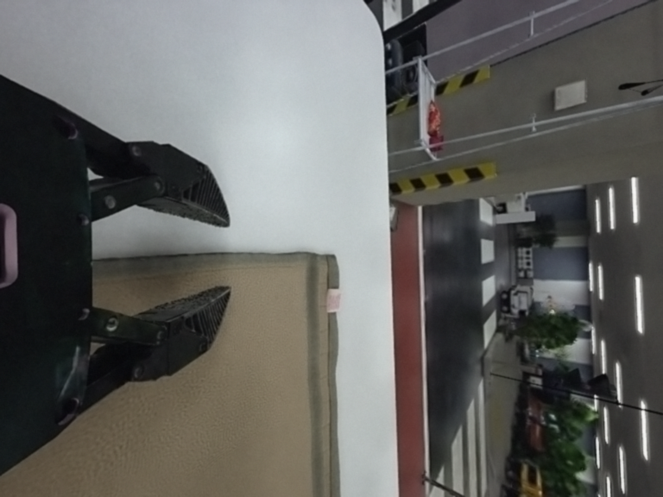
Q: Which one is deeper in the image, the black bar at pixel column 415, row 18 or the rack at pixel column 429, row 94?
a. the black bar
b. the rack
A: b
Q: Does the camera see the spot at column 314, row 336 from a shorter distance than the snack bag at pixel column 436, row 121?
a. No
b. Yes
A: b
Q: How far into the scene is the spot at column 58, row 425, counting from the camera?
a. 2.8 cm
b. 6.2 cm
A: b
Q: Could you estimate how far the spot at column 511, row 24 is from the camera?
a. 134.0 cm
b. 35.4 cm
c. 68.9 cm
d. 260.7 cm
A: a
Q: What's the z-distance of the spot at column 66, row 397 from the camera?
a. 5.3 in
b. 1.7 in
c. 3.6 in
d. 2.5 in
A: d
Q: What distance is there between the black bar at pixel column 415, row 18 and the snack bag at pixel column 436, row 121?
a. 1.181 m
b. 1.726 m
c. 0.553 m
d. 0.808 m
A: c
